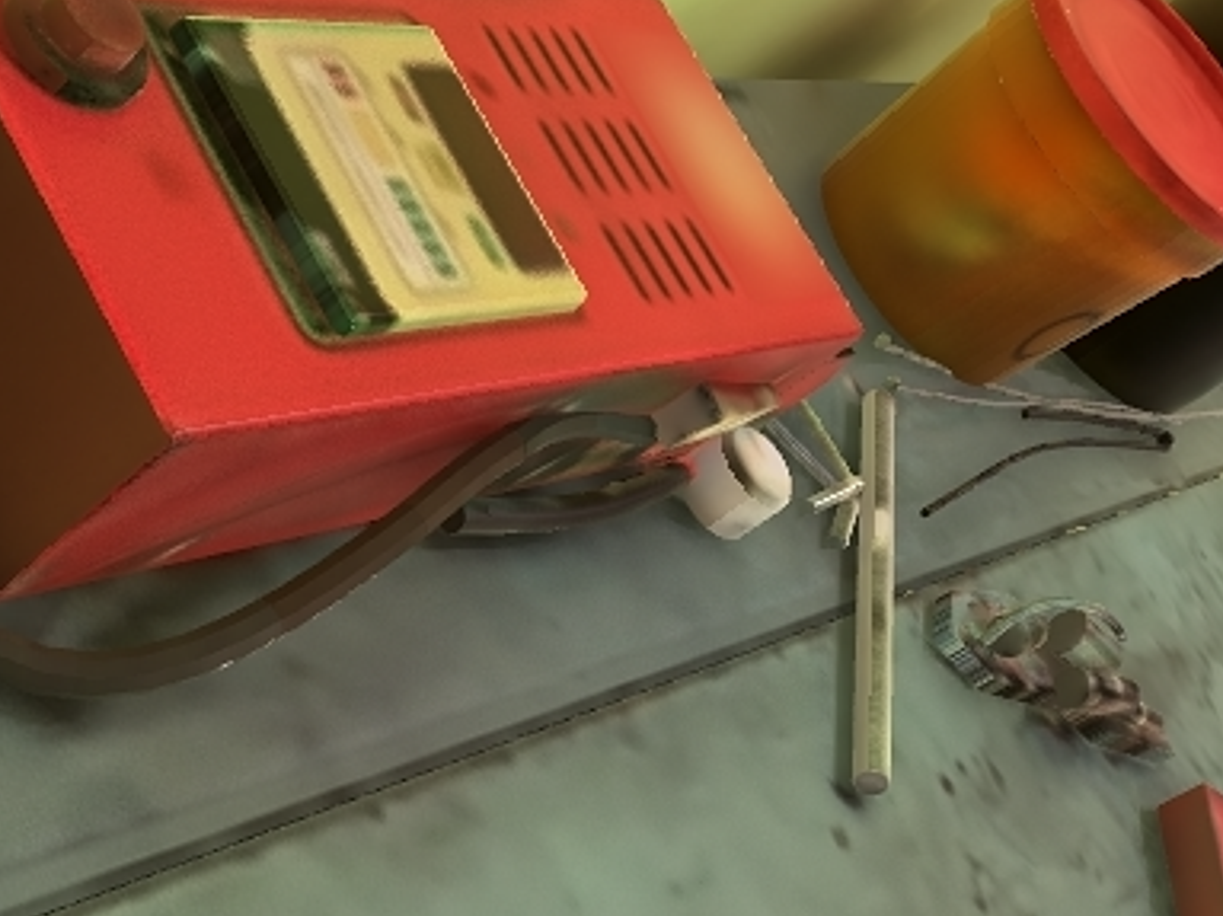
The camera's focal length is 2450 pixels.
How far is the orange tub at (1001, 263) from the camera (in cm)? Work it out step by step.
Real size: about 8.8 cm
Edges: (909, 89), (1092, 328)
Apparent size = sqrt((1092 - 909)^2 + (328 - 89)^2) = 301 px
Distance = focal length * real size / apparent size = 2450 * 8.8 / 301 = 71.6 cm
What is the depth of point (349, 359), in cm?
43.3
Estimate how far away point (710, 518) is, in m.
0.592
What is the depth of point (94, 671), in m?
0.412
